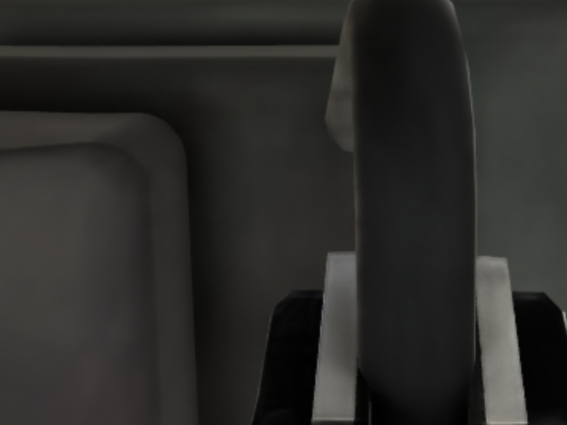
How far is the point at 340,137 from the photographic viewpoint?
225 mm

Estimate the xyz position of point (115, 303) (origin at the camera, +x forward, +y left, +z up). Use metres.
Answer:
(0.213, 0.028, -0.016)

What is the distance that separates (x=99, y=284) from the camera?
8.28 inches

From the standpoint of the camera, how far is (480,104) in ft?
0.874

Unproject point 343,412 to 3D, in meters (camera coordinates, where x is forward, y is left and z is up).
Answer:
(0.137, -0.007, -0.022)

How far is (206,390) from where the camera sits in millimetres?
250

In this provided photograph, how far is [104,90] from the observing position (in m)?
0.245

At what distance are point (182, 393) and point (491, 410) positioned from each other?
0.112 meters

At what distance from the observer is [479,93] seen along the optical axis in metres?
0.266

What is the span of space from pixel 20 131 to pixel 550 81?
11.2 cm

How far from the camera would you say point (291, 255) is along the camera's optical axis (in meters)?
0.243

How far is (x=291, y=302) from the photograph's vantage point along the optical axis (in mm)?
163

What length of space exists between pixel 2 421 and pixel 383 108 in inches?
4.11

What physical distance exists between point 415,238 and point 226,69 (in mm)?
120

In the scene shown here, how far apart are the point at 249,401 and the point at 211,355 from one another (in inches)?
0.48

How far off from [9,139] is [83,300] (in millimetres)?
31

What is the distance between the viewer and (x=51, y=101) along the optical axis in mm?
247

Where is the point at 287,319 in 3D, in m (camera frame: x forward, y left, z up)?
(0.159, -0.001, -0.014)
